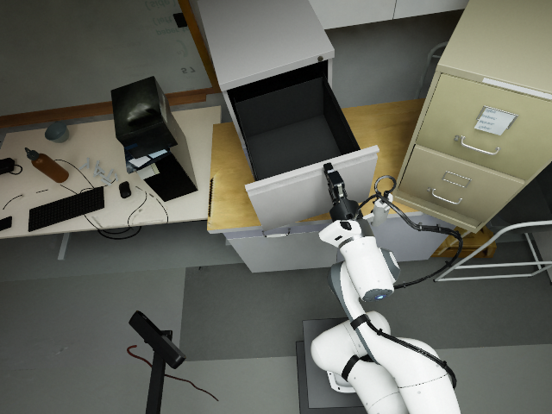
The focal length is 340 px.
Which is at a greater distance from the camera, the flask located at column 55, row 174 or the paper label located at column 492, row 126? Answer in a sentence. Answer: The flask lies farther out.
Find the depth of the black machine located at column 150, row 125. Answer in a sentence. Answer: The black machine located at column 150, row 125 sits about 1.42 m away.
In terms of distance to the camera, which is greater: pixel column 218, row 287 or the keyboard located at column 56, row 214? Answer in a sentence. Answer: That would be pixel column 218, row 287.
Which lies at the greater depth: pixel column 333, row 312 or pixel column 373, row 385? Answer in a sentence. Answer: Pixel column 333, row 312 is farther.
How far into the scene is the bowl located at column 59, row 137, counting from the camera? Tell me briefly. Answer: About 2.17 m from the camera.
Please report the distance between the lens and pixel column 185, row 59. Tell me briefly. Answer: Approximately 1.86 m.
